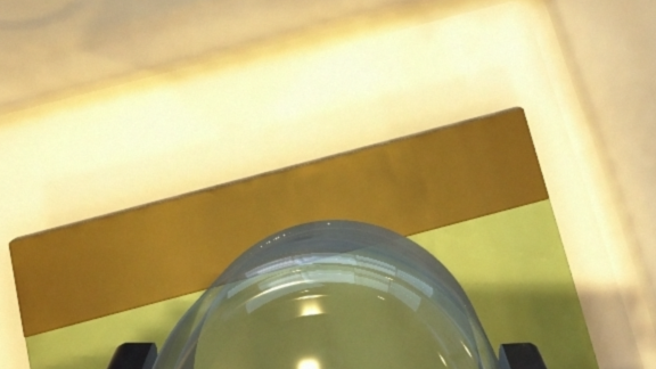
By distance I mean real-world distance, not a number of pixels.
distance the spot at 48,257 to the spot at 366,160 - 12.6 cm.
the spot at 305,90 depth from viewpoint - 34.2 cm.
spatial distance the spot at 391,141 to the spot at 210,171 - 8.5 cm.
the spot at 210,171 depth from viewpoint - 34.1 cm.
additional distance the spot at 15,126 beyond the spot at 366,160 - 4.5 cm.
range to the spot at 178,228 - 30.0 cm.
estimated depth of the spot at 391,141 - 30.3 cm.
